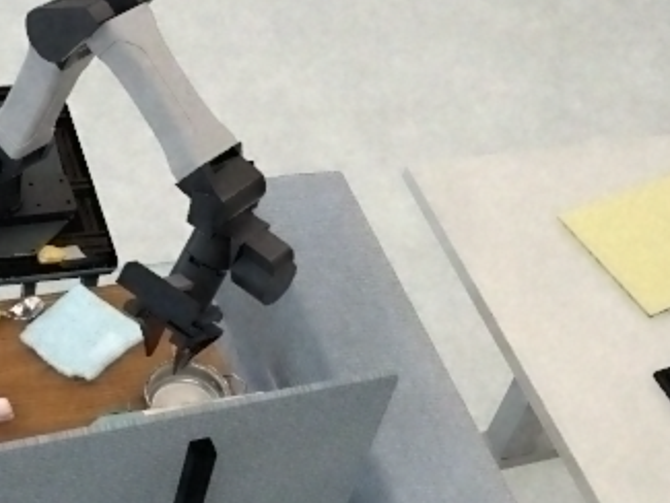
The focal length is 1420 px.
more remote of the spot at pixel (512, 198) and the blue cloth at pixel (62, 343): The spot at pixel (512, 198).
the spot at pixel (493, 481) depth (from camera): 5.1 ft.
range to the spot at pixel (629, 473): 5.9 ft.
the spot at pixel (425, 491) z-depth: 5.2 ft.
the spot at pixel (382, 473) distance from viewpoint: 5.3 ft.
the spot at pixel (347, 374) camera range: 5.5 ft.
